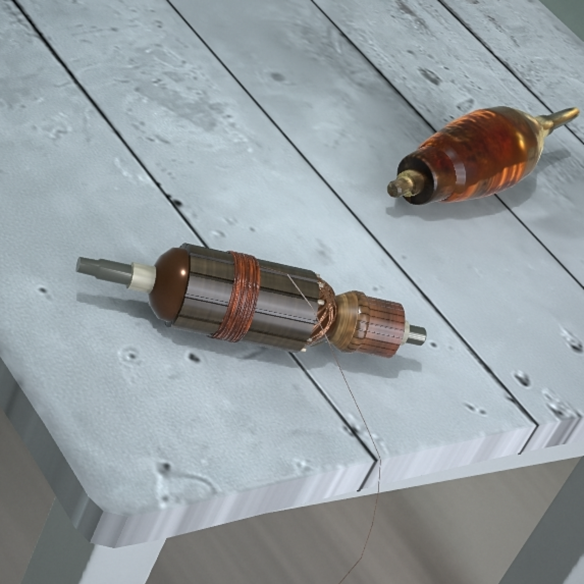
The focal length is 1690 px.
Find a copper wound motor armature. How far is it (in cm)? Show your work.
Position in the image: (265, 314)
Opposite edges: (76, 264), (425, 337)
Apparent size = sqrt((425 - 76)^2 + (337 - 264)^2) = 357 px
Actual size: about 14.4 cm
Depth = focal length * actual size / apparent size = 1690 * 14.4 / 357 = 68.2 cm
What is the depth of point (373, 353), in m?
0.670
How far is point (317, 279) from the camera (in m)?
0.655
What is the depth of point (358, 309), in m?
0.660
